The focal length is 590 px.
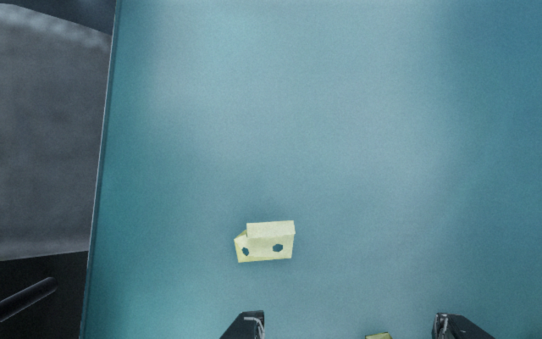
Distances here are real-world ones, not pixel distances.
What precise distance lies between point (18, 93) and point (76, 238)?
0.200 feet

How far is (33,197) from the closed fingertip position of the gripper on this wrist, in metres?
0.148

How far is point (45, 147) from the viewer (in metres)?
0.206

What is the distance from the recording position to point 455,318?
0.088 m

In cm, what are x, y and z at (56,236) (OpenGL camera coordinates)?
(-7.9, -2.5, -21.9)

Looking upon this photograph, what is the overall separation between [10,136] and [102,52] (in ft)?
0.170

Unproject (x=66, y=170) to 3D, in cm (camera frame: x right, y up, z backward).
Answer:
(-7.4, 0.0, -21.4)

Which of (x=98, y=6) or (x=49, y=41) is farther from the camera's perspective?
(x=98, y=6)

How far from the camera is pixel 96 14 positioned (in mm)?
859

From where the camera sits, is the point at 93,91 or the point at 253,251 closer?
the point at 253,251

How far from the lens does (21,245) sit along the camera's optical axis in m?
0.209

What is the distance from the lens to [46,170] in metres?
0.207

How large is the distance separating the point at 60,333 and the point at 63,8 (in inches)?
18.57

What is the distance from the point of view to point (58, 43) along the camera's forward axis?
0.695 ft

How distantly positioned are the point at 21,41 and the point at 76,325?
74.2cm

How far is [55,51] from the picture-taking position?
20.9cm

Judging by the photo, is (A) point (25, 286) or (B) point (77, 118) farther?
(A) point (25, 286)

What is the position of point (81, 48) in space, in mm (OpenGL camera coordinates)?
(-70, 45, -220)

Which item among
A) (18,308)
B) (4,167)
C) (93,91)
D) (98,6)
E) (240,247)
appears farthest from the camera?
(98,6)

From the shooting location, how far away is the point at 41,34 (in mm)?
207

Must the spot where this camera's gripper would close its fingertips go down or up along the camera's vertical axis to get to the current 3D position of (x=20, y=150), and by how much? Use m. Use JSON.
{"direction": "up", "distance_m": 0.030}

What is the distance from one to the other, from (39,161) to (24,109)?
18mm

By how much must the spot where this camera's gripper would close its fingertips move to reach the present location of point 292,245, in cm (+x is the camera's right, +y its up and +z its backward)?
(-0.7, 0.7, -3.8)

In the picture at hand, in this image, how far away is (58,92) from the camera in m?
0.209

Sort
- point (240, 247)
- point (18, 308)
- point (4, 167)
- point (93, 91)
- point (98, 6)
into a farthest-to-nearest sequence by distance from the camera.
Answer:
1. point (98, 6)
2. point (18, 308)
3. point (93, 91)
4. point (4, 167)
5. point (240, 247)

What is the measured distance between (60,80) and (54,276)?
0.719m
